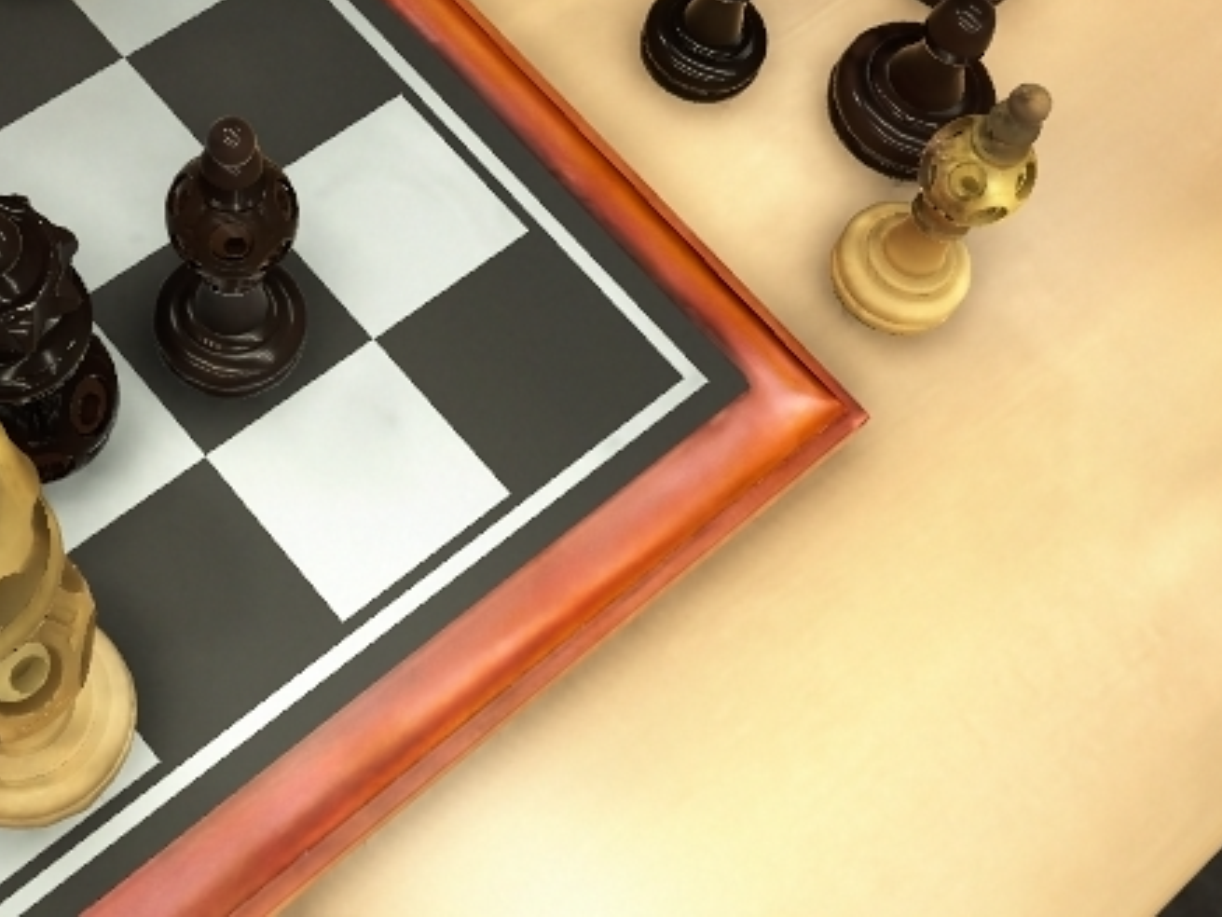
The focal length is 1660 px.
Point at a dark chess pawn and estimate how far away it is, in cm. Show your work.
Pixel: (896, 65)
Edge pixels: (847, 148), (992, 8)
Size in pixels = √((992 - 847)² + (148 - 8)²) = 202 px
Physical size ≈ 4.2 cm
Distance from the camera = focal length × physical size / size in pixels = 1660 × 4.2 / 202 = 34.5 cm
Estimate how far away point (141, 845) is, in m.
0.27
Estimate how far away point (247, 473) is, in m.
0.30
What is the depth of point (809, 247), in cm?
35.5
